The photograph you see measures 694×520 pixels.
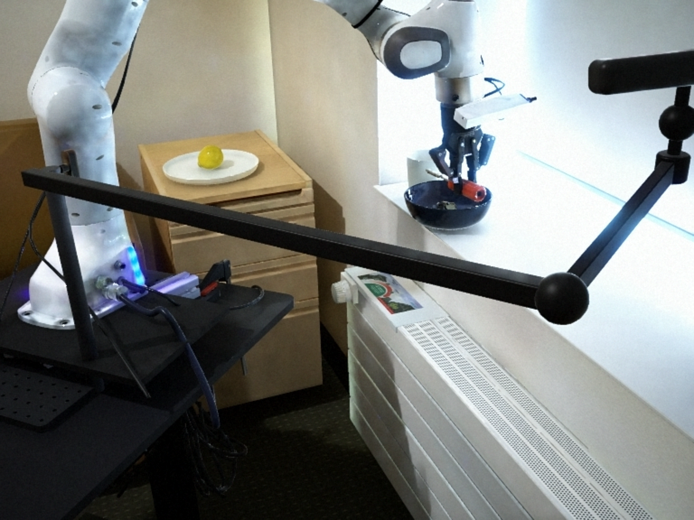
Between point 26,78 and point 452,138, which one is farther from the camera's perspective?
point 26,78

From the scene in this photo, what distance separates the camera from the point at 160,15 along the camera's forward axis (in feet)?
7.993

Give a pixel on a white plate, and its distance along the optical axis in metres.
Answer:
[192, 174], 2.084 metres

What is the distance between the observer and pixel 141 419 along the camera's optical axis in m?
1.096

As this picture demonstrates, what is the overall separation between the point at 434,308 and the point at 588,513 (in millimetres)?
631

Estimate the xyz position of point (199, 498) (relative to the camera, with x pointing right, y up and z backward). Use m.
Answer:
(-0.389, -0.629, -2.010)

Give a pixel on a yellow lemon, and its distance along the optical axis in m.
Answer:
[206, 159], 2.083 m

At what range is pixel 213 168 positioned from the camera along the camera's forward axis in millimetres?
2110

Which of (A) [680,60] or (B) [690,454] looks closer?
(A) [680,60]

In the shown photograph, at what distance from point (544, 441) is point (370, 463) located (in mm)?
952

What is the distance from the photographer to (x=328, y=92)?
2110 mm

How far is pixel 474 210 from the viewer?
153.4 centimetres

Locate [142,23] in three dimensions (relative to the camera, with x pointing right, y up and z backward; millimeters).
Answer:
(-650, 753, -2426)

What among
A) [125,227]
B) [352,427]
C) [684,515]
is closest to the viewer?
[684,515]

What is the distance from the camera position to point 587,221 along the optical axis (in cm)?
161.6

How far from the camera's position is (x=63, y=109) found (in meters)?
1.105

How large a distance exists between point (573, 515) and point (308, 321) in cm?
121.0

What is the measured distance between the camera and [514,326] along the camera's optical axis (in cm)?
136.3

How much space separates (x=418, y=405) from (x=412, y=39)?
0.711m
